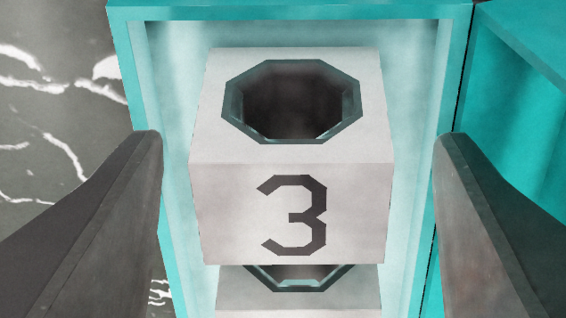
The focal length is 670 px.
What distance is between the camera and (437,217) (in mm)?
161

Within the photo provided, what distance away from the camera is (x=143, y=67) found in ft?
0.584

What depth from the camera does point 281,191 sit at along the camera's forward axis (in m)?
0.155

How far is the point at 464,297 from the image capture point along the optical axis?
139mm

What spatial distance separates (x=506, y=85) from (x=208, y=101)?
77 mm

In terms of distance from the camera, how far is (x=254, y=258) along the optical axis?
0.564ft

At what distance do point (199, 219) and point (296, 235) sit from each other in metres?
0.024

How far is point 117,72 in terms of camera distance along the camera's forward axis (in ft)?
0.649

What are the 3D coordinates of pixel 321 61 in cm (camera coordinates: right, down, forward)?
(1.0, -2.6, 17.7)

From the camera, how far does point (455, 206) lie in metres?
0.145

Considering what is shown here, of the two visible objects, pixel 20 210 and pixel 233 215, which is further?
pixel 20 210

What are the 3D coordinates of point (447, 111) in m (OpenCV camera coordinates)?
(0.044, -0.012, 0.176)

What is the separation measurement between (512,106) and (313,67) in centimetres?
5.5

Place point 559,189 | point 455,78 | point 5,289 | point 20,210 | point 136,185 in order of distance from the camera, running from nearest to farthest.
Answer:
point 5,289, point 136,185, point 455,78, point 559,189, point 20,210

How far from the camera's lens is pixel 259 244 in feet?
0.551

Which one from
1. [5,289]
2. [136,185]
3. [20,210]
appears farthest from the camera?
[20,210]

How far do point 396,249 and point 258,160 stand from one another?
10.6 cm

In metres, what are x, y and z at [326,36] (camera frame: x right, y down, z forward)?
(0.012, -0.033, 0.180)

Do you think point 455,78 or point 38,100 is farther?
point 38,100

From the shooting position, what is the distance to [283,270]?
0.232 m

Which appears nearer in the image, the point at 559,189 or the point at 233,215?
the point at 233,215

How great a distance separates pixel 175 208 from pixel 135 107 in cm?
5.2
